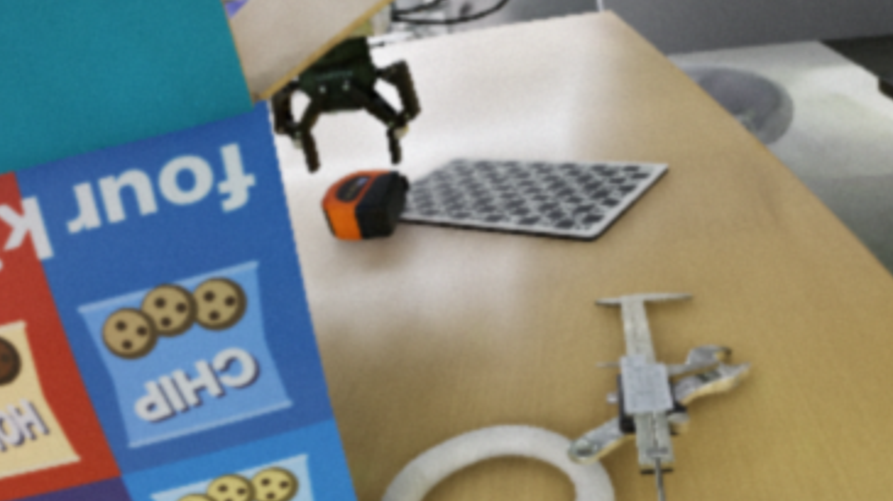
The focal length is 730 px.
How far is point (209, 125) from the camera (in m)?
0.216
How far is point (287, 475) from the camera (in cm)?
26.0
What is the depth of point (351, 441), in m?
0.426
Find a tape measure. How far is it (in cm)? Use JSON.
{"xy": [348, 211], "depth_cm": 73.3}
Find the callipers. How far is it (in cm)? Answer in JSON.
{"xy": [637, 384], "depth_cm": 36.8}
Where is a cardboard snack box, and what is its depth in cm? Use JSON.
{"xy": [79, 248], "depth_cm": 21.6}
